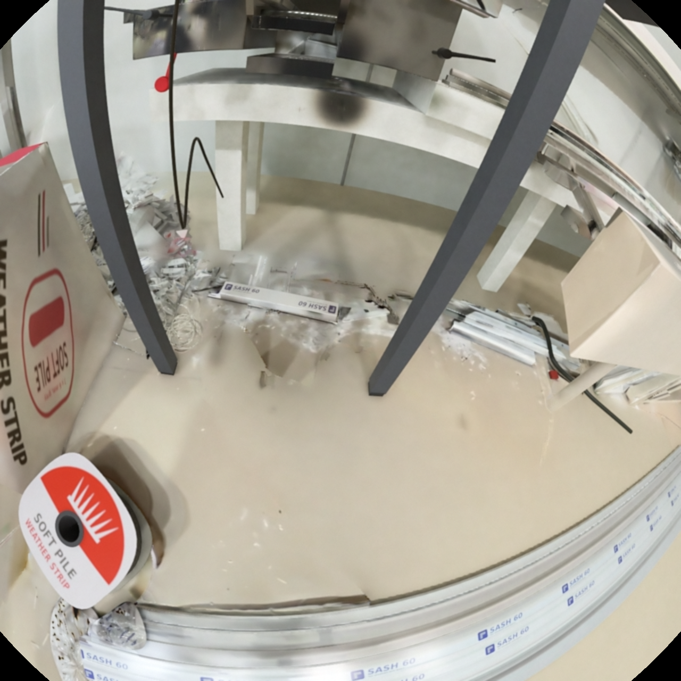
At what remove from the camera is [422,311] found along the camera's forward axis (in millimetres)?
516

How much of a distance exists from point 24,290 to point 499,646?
4.130ft

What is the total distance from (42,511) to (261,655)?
0.501 m

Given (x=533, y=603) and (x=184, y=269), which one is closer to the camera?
(x=533, y=603)

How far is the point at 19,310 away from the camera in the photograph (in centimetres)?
35.1

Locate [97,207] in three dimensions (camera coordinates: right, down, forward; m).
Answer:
(-0.345, -0.189, 0.313)

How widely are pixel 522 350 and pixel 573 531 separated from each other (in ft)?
2.098

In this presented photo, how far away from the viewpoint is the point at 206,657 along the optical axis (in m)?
0.320

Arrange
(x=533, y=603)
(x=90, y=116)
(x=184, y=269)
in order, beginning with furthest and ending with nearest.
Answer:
(x=184, y=269), (x=533, y=603), (x=90, y=116)

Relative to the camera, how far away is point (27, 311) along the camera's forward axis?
14.76 inches

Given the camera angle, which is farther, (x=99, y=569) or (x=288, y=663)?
(x=288, y=663)

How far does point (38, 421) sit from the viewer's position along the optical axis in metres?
0.421

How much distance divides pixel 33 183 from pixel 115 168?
27.9 centimetres

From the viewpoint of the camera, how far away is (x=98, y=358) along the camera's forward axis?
0.641 meters

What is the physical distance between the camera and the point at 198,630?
35.7cm

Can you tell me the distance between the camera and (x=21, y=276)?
344 mm

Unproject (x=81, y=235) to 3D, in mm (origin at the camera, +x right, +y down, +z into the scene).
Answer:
(-609, -246, 517)
